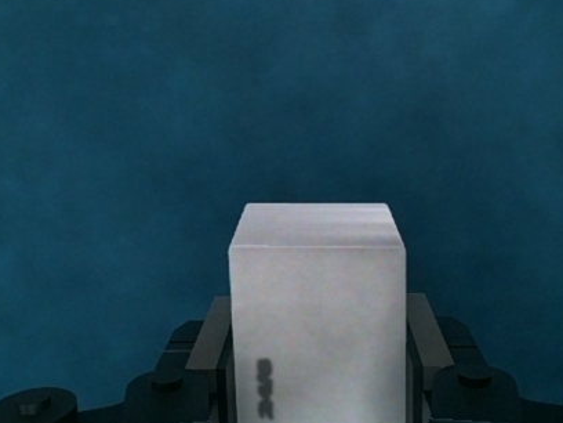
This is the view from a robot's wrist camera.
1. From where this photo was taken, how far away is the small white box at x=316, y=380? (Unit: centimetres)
about 13.1 cm
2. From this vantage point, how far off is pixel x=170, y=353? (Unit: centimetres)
about 13.9 cm
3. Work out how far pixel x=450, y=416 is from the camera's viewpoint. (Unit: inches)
about 4.1 in
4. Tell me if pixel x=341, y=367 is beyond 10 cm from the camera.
yes
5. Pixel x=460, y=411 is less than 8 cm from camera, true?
no
